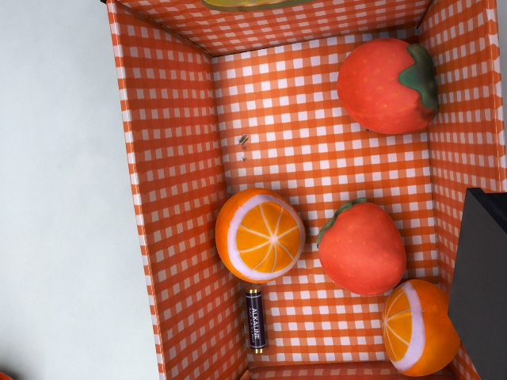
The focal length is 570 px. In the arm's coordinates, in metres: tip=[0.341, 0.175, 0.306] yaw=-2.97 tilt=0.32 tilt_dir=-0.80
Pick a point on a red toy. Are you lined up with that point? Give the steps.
Red toy: pixel (392, 95)
Where the gripper would land: (310, 134)
Offset right in the picture: about 0.047 m
Offset up in the picture: about 0.023 m
Picture right, in the arm's axes = (cos(yaw), sin(yaw)) = (cos(-2.97), sin(-2.97)) = (-0.985, -0.171)
Picture up, in the arm's axes = (-sin(yaw), cos(yaw)) = (0.171, -0.985)
Move = offset right * picture right + offset up * picture up = 0.047 * (-0.985, -0.171) + 0.023 * (0.171, -0.985) = (-0.042, -0.031) m
New position = tip + move = (0.341, 0.175) + (-0.042, -0.031) = (0.299, 0.144) m
Length of the move = sqrt((-0.042)^2 + (-0.031)^2) = 0.052 m
Lined up (within 0.02 m)? 0.052 >= 0.02, so no
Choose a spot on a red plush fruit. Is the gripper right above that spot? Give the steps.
Red plush fruit: pixel (360, 249)
Where the gripper would land: (310, 134)
Offset right in the picture: about 0.032 m
Offset up in the picture: about -0.061 m
Picture right, in the arm's axes = (cos(yaw), sin(yaw)) = (cos(-2.97), sin(-2.97)) = (-0.985, -0.171)
Picture up, in the arm's axes = (-sin(yaw), cos(yaw)) = (0.171, -0.985)
Move = offset right * picture right + offset up * picture up = 0.032 * (-0.985, -0.171) + (-0.061) * (0.171, -0.985) = (-0.042, 0.055) m
New position = tip + move = (0.341, 0.175) + (-0.042, 0.055) = (0.299, 0.230) m
Length of the move = sqrt((-0.042)^2 + 0.055^2) = 0.069 m
Lined up (within 0.02 m)? 0.069 >= 0.02, so no
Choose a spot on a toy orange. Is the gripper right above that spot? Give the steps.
Toy orange: pixel (269, 240)
Where the gripper would land: (310, 134)
Offset right in the picture: about -0.019 m
Offset up in the picture: about -0.060 m
Picture right, in the arm's axes = (cos(yaw), sin(yaw)) = (cos(-2.97), sin(-2.97)) = (-0.985, -0.171)
Picture up, in the arm's axes = (-sin(yaw), cos(yaw)) = (0.171, -0.985)
Move = offset right * picture right + offset up * picture up = -0.019 * (-0.985, -0.171) + (-0.060) * (0.171, -0.985) = (0.008, 0.062) m
New position = tip + move = (0.341, 0.175) + (0.008, 0.062) = (0.349, 0.237) m
Length of the move = sqrt(0.008^2 + 0.062^2) = 0.063 m
Lined up (within 0.02 m)? 0.063 >= 0.02, so no
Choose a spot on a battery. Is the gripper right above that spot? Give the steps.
Battery: pixel (254, 336)
Where the gripper would land: (310, 134)
Offset right in the picture: about -0.034 m
Offset up in the picture: about -0.132 m
Picture right, in the arm's axes = (cos(yaw), sin(yaw)) = (cos(-2.97), sin(-2.97)) = (-0.985, -0.171)
Picture up, in the arm's axes = (-sin(yaw), cos(yaw)) = (0.171, -0.985)
Move = offset right * picture right + offset up * picture up = -0.034 * (-0.985, -0.171) + (-0.132) * (0.171, -0.985) = (0.011, 0.136) m
New position = tip + move = (0.341, 0.175) + (0.011, 0.136) = (0.352, 0.311) m
Length of the move = sqrt(0.011^2 + 0.136^2) = 0.136 m
Lined up (within 0.02 m)? 0.136 >= 0.02, so no
